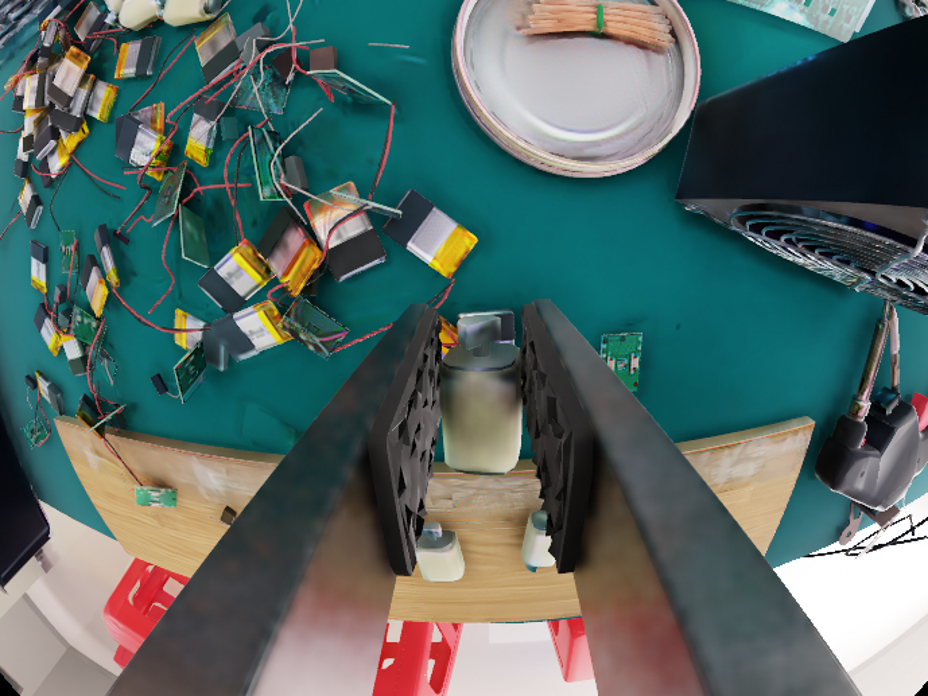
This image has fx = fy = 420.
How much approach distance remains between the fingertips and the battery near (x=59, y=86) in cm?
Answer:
4.8
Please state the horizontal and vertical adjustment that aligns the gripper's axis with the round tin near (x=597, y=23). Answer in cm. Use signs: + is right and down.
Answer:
(4.2, -10.0)
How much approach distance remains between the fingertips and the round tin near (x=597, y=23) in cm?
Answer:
5.7
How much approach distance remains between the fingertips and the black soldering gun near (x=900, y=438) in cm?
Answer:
3.6
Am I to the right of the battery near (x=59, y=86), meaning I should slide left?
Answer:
Yep.
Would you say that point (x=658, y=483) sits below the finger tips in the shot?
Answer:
Yep.
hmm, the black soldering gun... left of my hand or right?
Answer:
right
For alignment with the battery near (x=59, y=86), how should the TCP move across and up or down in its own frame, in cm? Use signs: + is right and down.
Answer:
(-21.3, -10.9)
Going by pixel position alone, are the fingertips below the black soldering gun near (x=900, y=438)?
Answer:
Nope.
